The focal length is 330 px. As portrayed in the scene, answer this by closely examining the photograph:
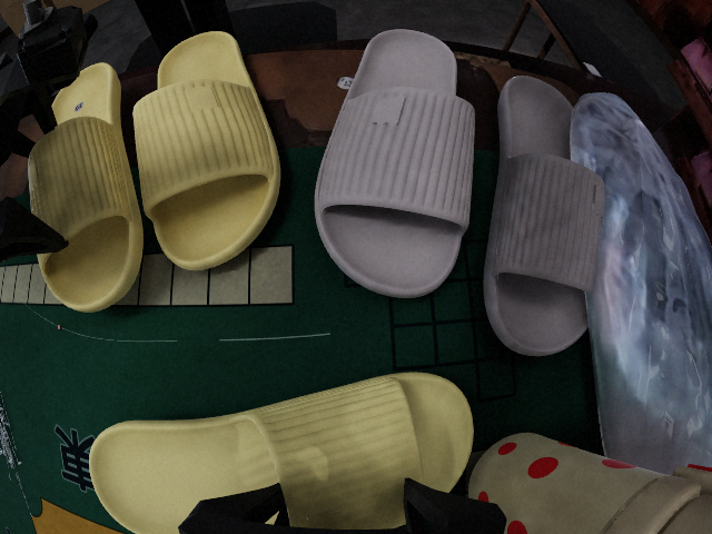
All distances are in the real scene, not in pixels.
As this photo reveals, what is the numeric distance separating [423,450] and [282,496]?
10.0cm

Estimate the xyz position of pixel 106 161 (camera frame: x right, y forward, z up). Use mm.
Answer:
(-168, 167, 71)

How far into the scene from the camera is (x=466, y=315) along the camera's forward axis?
21.6cm

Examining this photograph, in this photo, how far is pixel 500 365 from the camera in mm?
208

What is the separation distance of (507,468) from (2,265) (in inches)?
19.58

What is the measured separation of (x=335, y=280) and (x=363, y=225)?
4.2cm

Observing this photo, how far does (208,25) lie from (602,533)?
782mm

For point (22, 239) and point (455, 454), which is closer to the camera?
point (22, 239)

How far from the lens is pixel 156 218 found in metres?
0.202

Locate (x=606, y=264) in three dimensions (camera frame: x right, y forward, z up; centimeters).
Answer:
(16.5, 17.1, 0.2)

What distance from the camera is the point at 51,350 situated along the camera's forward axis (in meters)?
0.193

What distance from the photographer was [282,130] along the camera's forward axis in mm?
251

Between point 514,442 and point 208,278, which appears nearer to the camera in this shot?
point 514,442

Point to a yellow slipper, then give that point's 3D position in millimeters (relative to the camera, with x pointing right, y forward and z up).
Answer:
[211,108], at (-96, 187, 106)

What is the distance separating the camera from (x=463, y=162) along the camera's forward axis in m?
0.184

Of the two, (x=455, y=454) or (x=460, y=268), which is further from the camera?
(x=460, y=268)

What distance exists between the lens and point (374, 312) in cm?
21.5

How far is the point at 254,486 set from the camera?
0.161 meters
